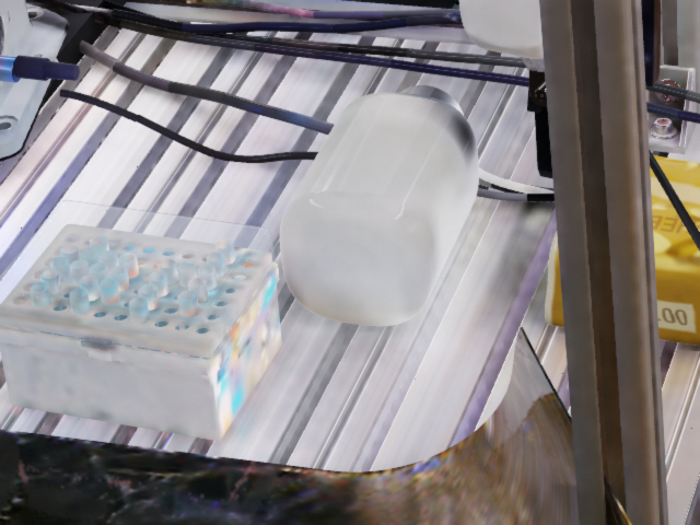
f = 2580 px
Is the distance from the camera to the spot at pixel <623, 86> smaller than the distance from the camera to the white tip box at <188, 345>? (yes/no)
yes
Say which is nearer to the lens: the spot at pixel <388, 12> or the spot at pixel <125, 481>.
The spot at pixel <125, 481> is the nearer one.
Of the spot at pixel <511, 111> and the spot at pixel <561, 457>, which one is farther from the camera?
My answer is the spot at pixel <511, 111>.
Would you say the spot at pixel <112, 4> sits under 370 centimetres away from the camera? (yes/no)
yes
